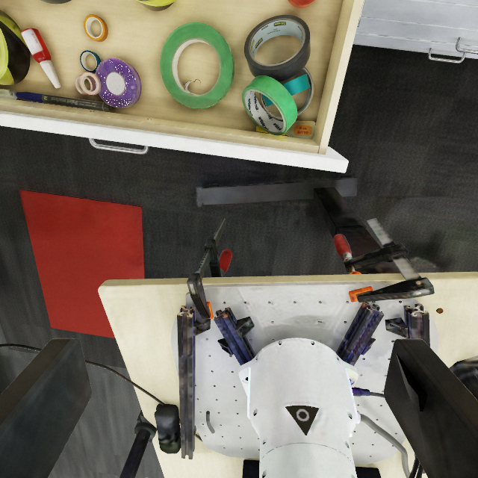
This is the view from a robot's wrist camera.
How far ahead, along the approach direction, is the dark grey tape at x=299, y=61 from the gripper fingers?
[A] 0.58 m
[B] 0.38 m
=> [B]
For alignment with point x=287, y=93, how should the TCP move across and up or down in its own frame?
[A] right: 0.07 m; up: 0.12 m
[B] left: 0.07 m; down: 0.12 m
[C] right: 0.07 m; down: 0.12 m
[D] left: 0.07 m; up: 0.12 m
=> [A]
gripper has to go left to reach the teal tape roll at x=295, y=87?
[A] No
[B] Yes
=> [A]
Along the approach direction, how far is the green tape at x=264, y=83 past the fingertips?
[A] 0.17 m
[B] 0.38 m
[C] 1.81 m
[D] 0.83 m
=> [B]
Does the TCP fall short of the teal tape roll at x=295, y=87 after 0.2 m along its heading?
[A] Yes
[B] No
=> [A]
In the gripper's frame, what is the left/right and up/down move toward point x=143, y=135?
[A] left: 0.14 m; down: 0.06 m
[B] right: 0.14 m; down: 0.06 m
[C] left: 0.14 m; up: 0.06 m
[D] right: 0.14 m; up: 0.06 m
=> [C]
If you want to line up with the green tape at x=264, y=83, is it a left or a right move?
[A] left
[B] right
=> [B]
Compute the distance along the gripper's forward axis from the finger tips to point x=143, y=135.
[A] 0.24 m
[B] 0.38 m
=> [B]
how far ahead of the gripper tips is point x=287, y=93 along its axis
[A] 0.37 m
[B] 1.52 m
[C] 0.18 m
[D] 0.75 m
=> [A]
